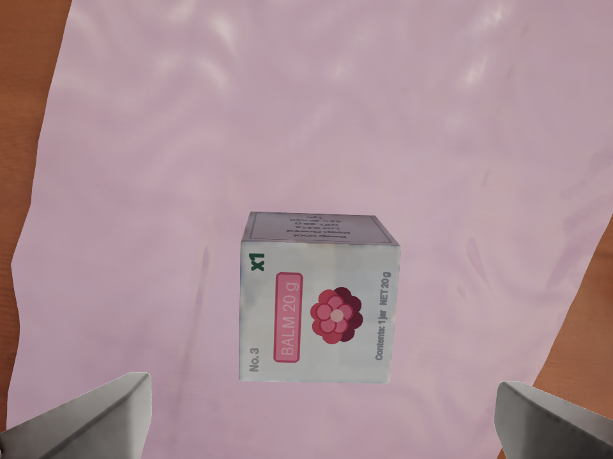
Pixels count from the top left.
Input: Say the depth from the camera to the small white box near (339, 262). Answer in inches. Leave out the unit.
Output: 5.8
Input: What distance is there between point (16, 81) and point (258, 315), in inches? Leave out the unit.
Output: 4.5
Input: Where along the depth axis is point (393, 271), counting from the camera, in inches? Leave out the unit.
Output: 5.8
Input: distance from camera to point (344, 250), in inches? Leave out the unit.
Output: 5.8
